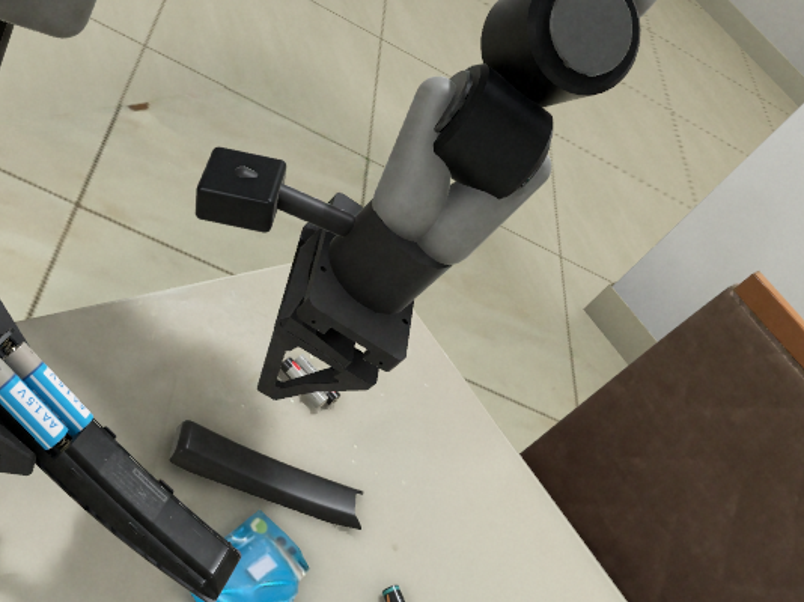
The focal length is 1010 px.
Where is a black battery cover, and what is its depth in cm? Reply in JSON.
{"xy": [277, 488], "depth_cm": 77.3}
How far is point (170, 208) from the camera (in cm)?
214.8
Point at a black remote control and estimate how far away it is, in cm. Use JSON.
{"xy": [107, 483], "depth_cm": 47.6}
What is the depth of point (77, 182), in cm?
205.6
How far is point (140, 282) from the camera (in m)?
1.975
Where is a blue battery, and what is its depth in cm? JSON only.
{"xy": [53, 428], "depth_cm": 46.6}
